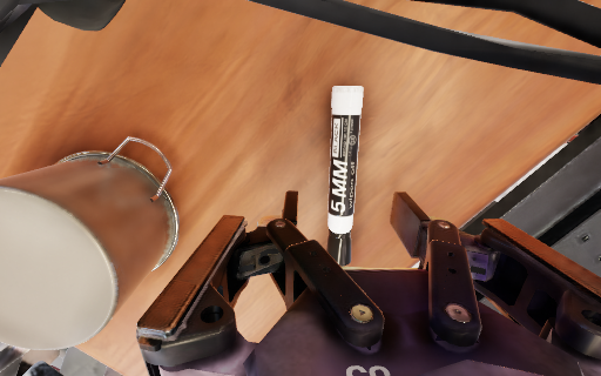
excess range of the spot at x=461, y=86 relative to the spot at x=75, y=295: 3.6 cm
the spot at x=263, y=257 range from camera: 11.7 cm
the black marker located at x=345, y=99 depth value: 15.6 cm
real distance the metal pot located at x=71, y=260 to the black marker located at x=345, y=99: 15.9 cm
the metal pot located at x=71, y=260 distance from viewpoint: 12.8 cm
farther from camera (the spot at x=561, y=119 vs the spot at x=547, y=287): the spot at x=561, y=119
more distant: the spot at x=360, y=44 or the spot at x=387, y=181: the spot at x=387, y=181
